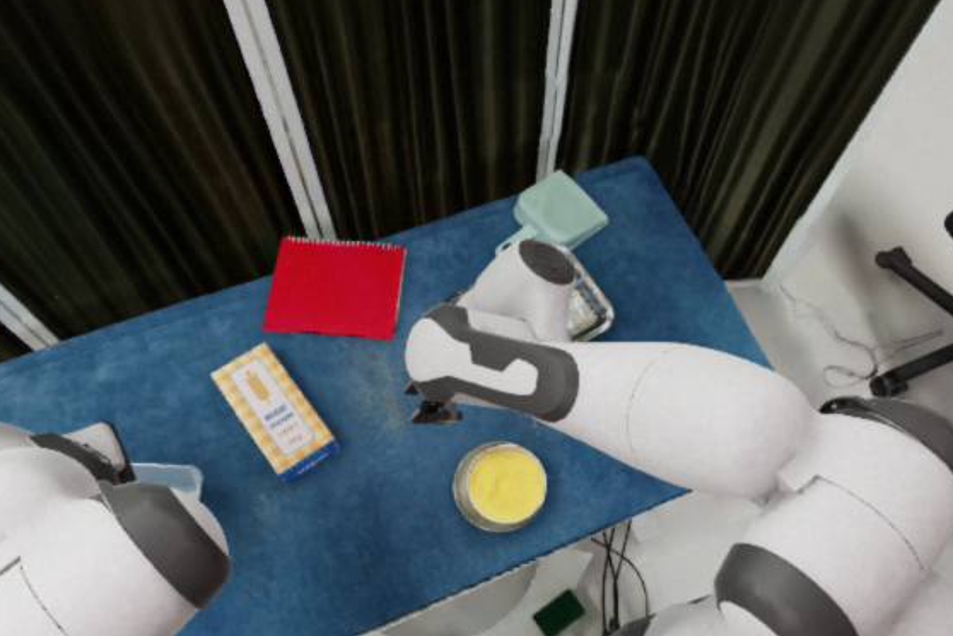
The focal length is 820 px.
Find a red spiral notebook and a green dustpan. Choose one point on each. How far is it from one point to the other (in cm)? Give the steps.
Red spiral notebook: pixel (321, 300), depth: about 138.2 cm
Green dustpan: pixel (566, 211), depth: about 146.4 cm
Offset in the image plane: about 44.6 cm
Depth offset = 146.4 - 138.2 = 8.2 cm
Distance = sqrt(offset in the image plane^2 + depth offset^2) = sqrt(44.6^2 + 8.2^2) = 45.3 cm
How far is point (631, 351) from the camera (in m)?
0.660
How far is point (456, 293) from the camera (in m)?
1.390
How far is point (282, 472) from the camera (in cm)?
122.0
